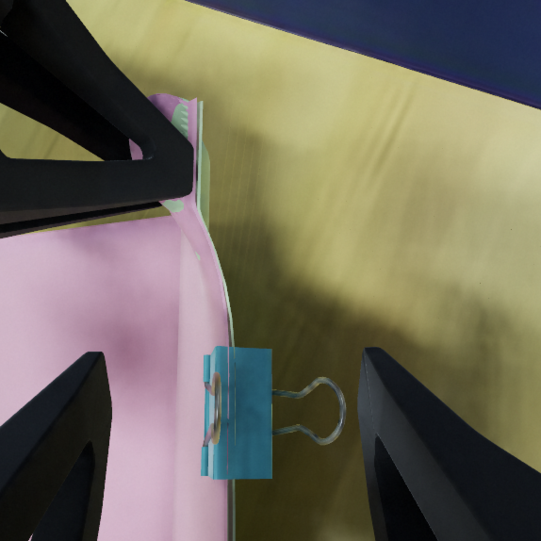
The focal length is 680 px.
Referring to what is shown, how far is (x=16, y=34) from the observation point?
5.81 inches

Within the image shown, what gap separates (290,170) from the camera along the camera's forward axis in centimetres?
30.3

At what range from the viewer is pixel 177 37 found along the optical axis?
13.01 inches

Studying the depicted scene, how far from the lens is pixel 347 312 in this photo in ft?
0.932

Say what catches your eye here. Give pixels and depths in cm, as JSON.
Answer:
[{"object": "teal binder clip", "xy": [248, 399], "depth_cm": 17.4}]

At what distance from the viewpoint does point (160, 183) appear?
168 mm

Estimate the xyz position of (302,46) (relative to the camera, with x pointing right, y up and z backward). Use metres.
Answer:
(0.015, 0.106, -0.317)

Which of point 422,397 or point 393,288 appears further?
point 393,288

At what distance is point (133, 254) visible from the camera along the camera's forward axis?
0.290 metres

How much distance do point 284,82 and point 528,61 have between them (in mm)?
108

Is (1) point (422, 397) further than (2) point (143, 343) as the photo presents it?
No

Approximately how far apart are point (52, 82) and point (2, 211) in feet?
0.186

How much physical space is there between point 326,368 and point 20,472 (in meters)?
0.213

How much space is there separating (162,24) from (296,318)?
0.164 meters

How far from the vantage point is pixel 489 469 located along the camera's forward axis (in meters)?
0.074

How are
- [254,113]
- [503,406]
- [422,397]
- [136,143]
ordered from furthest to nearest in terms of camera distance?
[254,113]
[503,406]
[136,143]
[422,397]

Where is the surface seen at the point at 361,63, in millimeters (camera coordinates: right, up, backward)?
(42, 95, -310)

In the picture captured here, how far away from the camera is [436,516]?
0.254ft
